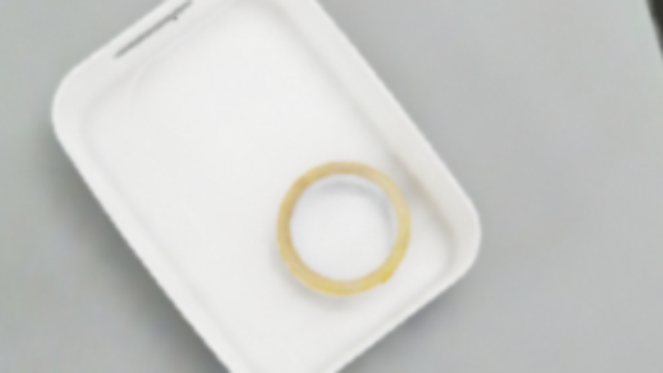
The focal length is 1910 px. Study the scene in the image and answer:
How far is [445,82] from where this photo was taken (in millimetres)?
1411

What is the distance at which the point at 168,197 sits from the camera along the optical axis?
4.564 ft

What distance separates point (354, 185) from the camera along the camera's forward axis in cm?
139.6

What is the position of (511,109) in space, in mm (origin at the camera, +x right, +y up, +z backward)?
(133, 57, -1410)

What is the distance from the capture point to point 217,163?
139.5cm

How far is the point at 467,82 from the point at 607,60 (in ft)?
0.35

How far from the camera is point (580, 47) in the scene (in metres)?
1.42

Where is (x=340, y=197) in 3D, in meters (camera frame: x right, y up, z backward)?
(0.006, -0.008, -1.394)

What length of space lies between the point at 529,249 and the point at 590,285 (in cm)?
5.2

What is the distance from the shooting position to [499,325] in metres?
1.39

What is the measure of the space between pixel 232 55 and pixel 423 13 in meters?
0.15

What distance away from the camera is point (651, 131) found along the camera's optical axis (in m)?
1.41

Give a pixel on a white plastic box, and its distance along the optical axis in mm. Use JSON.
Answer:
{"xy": [236, 106], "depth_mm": 1401}

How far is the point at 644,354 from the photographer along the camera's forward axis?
138.9cm

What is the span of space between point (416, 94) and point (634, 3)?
17.8 cm

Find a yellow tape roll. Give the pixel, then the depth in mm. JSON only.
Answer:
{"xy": [327, 288], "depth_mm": 1347}
